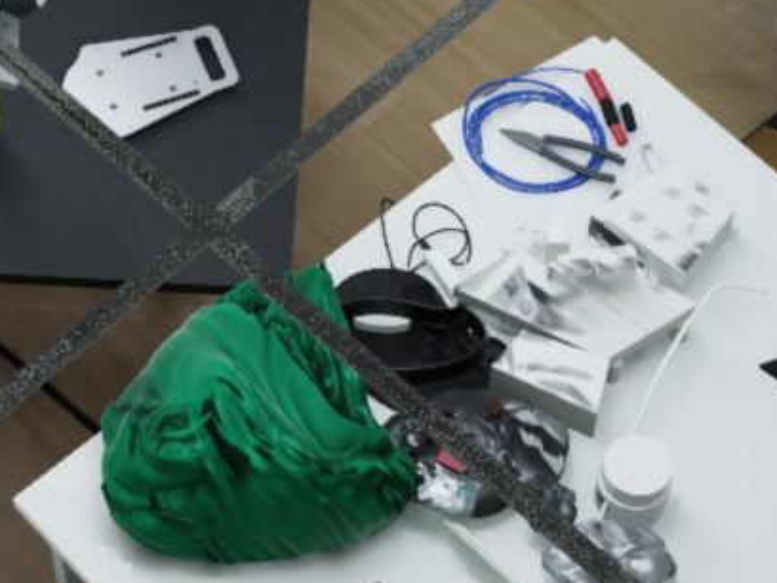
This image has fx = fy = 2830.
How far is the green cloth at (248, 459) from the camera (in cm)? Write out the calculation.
True size ≈ 39.1 cm
Edges: (144, 368), (347, 546)
Apparent size = √((347 - 144)² + (546 - 368)²) = 270 px
Distance from the camera = focal length × true size / apparent size = 2830 × 39.1 / 270 = 409.8 cm
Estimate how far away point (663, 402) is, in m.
4.24
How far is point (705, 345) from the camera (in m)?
4.29
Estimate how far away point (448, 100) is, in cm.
537.9
